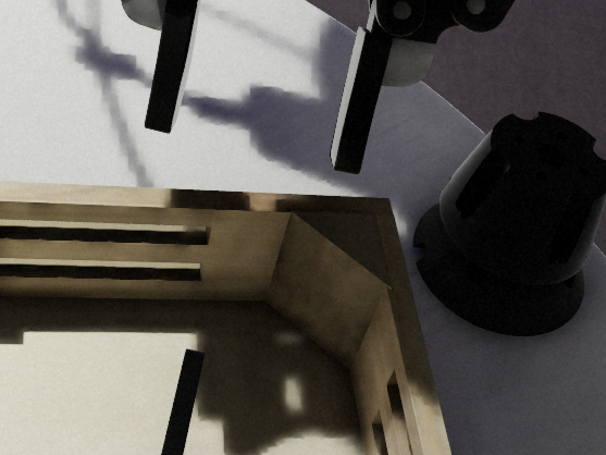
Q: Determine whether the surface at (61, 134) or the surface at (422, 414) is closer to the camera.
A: surface at (422, 414)
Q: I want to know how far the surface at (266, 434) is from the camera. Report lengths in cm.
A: 34.0
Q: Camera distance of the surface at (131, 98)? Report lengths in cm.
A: 43.5
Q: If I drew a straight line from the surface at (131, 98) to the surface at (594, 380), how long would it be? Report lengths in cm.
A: 22.4
